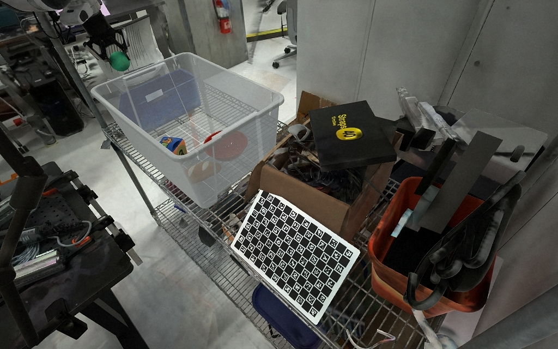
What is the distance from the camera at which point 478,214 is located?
49.8 centimetres

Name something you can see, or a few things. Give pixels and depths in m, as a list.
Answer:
- checkerboard patterned board [308, 254]: 0.674 m
- flat black box [358, 142]: 0.678 m
- green ball [121, 62]: 1.004 m
- clear plastic bin [247, 105]: 1.012 m

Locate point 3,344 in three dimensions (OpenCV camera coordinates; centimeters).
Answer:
(-59.0, 36.5, 60.9)

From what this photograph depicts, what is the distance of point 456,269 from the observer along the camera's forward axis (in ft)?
1.363

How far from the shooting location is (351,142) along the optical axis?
0.684 m

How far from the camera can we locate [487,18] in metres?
1.012

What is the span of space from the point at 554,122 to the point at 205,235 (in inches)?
58.82

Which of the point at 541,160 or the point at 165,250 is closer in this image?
the point at 541,160

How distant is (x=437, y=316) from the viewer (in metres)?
1.001

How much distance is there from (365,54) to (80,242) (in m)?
1.418

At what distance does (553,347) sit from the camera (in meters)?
0.360

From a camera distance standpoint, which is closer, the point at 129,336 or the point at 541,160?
the point at 541,160

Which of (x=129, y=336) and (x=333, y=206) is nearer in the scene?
(x=333, y=206)

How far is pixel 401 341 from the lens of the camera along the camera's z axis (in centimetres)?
112.6

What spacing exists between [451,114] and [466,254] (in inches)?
36.75

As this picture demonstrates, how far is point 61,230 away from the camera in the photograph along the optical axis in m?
0.756

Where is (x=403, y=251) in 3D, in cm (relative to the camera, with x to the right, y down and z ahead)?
(27.5, 16.9, 62.9)

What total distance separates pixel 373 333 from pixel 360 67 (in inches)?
49.50
